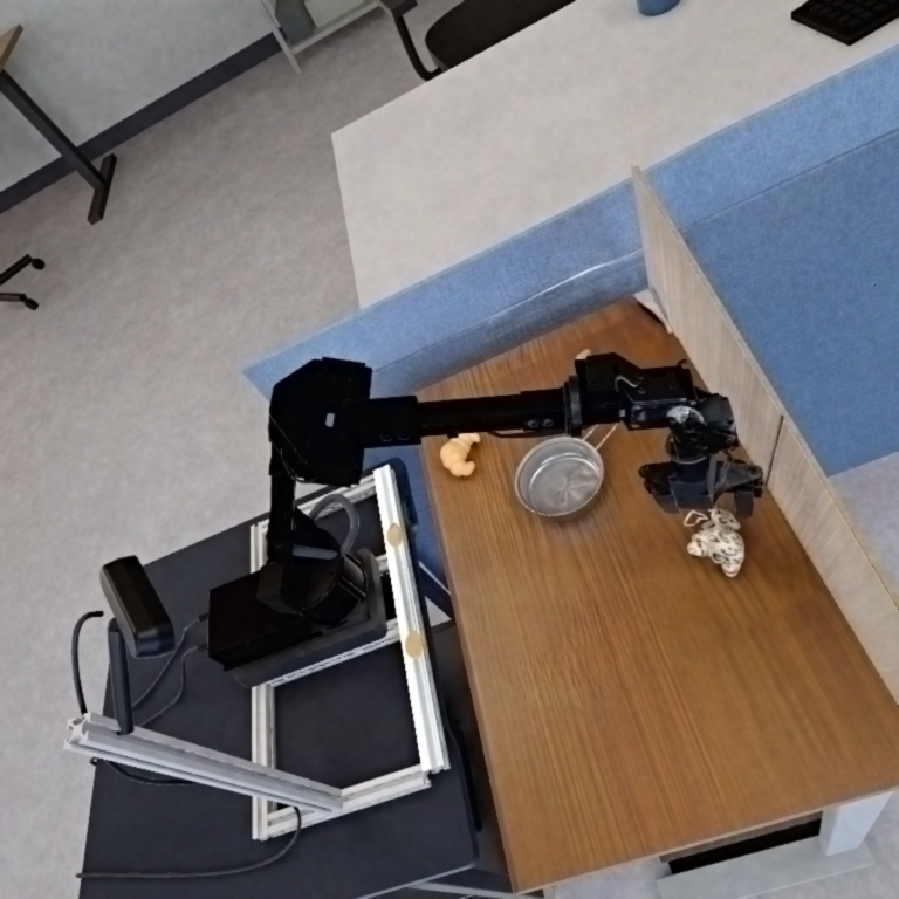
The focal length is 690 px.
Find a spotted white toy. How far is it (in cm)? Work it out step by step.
Pixel: (720, 532)
Endpoints: (711, 560), (733, 516)
Size in the image = √((733 − 711)² + (560 − 516)²) = 49 px
Real size ≈ 4.8 cm
Distance = focal length × real size / size in the image = 690 × 4.8 / 49 = 67.6 cm
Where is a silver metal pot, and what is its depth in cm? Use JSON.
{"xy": [542, 487], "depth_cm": 78.8}
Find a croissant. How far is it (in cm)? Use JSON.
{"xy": [458, 450], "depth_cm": 83.8}
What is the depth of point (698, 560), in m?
0.67
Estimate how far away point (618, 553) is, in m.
0.71
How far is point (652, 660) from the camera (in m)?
0.64
